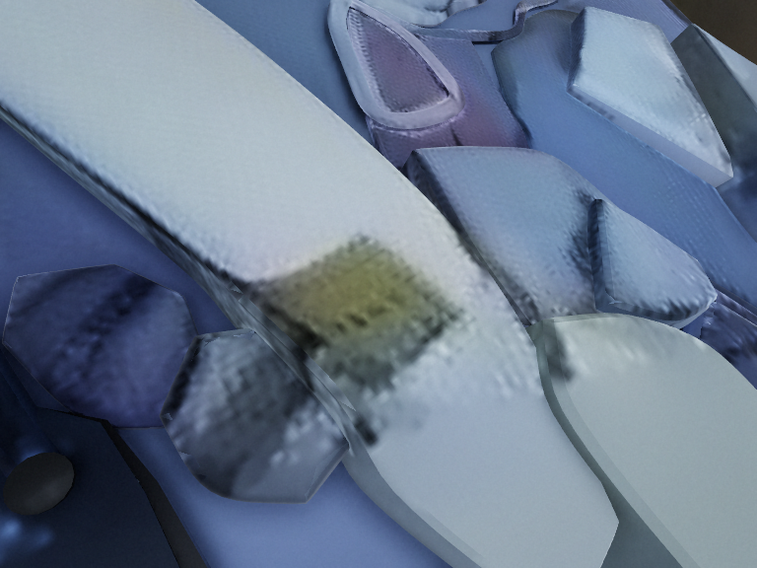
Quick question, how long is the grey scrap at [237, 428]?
approx. 4.1 centimeters
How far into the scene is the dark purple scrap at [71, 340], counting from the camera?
approx. 8.4 centimeters
